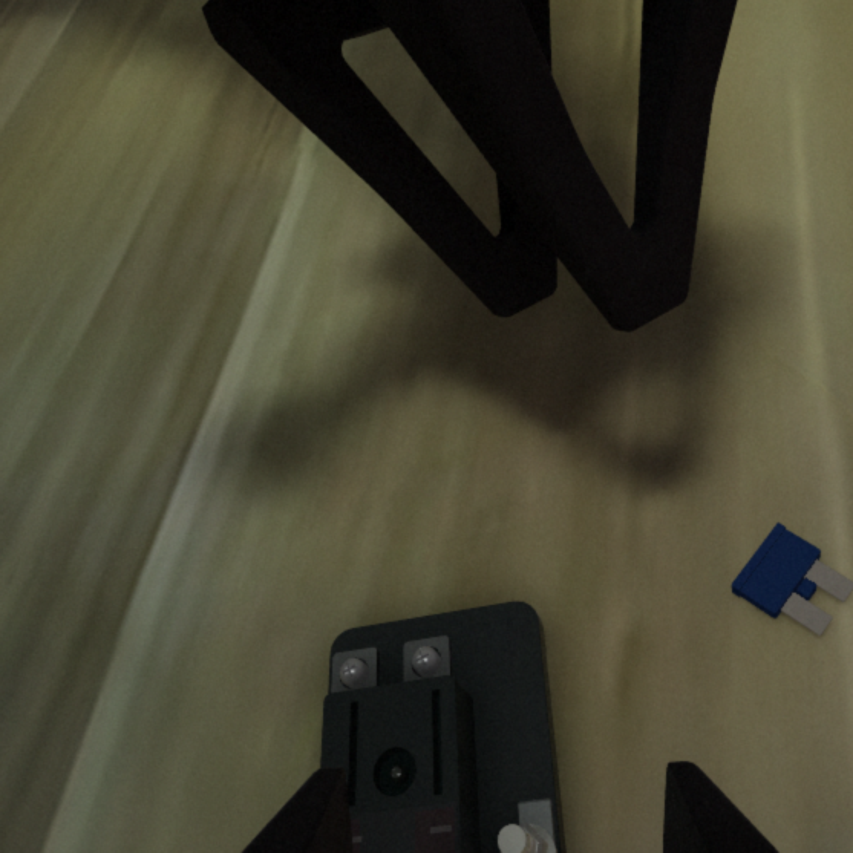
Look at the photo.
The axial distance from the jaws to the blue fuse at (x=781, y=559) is 84 millimeters.
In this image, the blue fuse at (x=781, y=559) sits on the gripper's right.
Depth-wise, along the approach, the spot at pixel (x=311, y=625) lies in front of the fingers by 100 millimeters.
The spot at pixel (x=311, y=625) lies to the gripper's left.
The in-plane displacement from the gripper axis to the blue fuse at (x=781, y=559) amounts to 59 millimeters to the right and 18 millimeters down.
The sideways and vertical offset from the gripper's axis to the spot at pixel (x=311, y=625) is 45 millimeters to the left and 46 millimeters down.
